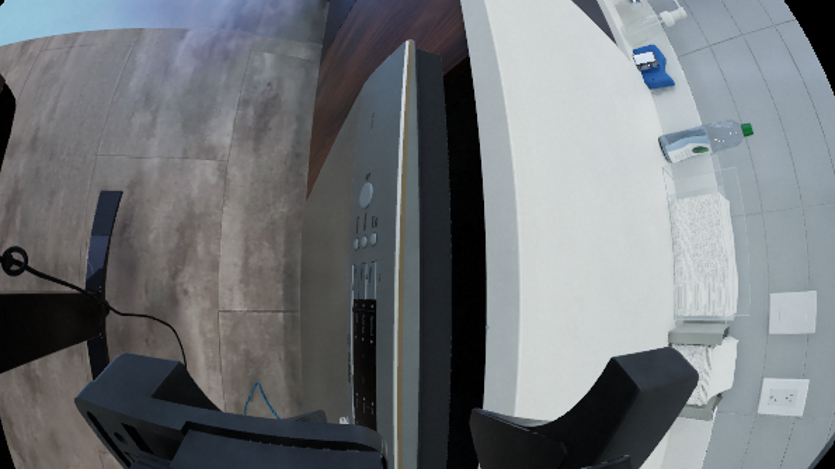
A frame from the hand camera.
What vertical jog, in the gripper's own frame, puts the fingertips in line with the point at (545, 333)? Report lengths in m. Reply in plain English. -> For the arm to point straight at the point at (545, 333), its up/down shift in the tool frame is 0.011 metres down.
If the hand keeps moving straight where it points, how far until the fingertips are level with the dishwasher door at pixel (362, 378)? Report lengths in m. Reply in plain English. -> Only counting the approach direction, the dishwasher door at pixel (362, 378) is forward of the fingertip plane by 0.096 metres.
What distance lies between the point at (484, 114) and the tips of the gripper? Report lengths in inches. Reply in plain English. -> The straight-line distance between the gripper tips and the point at (484, 114) is 9.6 inches.
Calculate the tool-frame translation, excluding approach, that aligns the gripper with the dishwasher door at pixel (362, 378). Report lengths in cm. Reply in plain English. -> The sideways and vertical offset from the gripper's axis to the dishwasher door at pixel (362, 378) is 2.9 centimetres left and 6.3 centimetres down.
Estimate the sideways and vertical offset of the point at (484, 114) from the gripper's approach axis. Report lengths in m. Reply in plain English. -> The alignment correction needed for the point at (484, 114) in gripper coordinates is 0.075 metres right and 0.148 metres up.
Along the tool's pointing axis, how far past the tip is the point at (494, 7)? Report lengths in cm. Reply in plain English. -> The forward distance from the fingertips along the gripper's pointing direction to the point at (494, 7) is 22.4 centimetres.
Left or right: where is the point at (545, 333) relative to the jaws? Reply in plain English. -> The point at (545, 333) is positioned to the gripper's right.
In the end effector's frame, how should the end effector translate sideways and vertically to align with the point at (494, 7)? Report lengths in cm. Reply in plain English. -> To line the gripper up with the point at (494, 7) in its own frame, it should move 9.8 centimetres right and 27.0 centimetres up.
